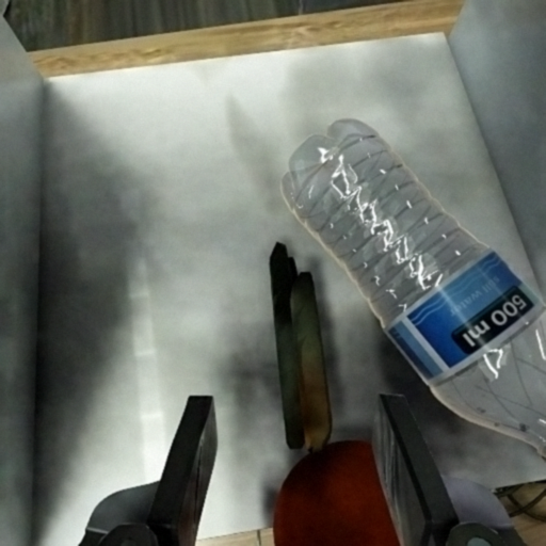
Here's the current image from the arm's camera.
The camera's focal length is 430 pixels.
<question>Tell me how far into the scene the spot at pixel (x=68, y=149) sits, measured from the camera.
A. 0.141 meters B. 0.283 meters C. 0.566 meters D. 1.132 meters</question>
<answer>B</answer>
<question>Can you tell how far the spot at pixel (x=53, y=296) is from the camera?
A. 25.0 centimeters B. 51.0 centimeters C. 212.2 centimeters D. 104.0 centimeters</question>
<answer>A</answer>
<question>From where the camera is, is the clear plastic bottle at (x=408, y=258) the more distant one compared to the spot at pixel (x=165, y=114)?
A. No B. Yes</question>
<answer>A</answer>
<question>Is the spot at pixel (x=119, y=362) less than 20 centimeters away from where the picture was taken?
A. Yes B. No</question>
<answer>B</answer>
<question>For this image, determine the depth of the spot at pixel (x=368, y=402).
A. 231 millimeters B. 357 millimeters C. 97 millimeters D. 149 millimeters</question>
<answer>A</answer>
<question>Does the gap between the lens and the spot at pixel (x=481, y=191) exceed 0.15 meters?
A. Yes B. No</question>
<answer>A</answer>
